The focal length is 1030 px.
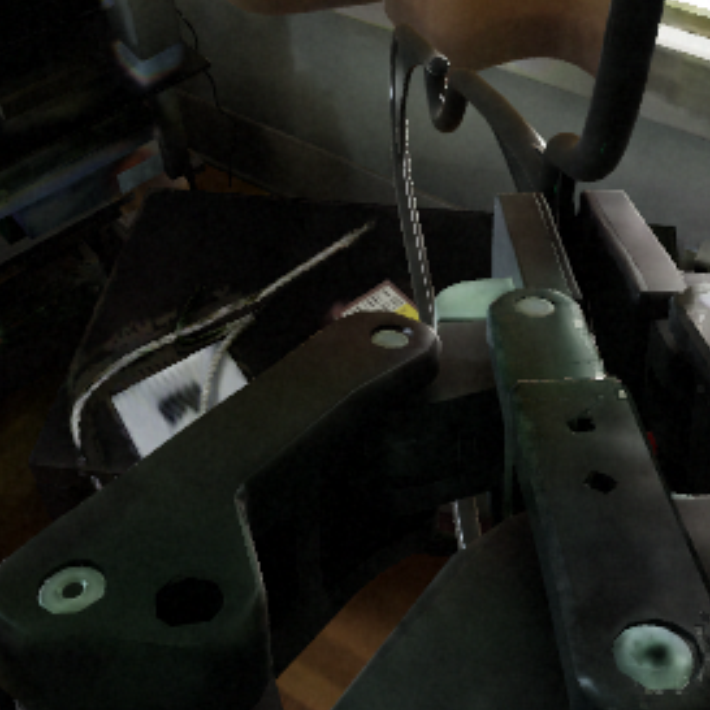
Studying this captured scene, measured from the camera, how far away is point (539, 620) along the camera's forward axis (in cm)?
8.8

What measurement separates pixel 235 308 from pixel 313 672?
593 millimetres

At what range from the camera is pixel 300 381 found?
11.5 centimetres

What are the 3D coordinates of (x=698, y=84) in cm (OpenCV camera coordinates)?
(52.3, -41.1, 152.7)

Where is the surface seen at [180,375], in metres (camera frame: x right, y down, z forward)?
(-0.254, 0.025, 1.537)

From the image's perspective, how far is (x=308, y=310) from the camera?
160.8 centimetres

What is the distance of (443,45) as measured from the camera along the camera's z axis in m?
1.466

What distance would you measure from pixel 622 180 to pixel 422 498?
1775mm

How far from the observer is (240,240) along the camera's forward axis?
5.580ft

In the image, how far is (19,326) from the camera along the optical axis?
204.4cm

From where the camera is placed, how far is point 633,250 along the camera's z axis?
0.480 ft

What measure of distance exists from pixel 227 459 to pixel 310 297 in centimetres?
152.5

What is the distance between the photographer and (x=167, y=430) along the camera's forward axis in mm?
1482
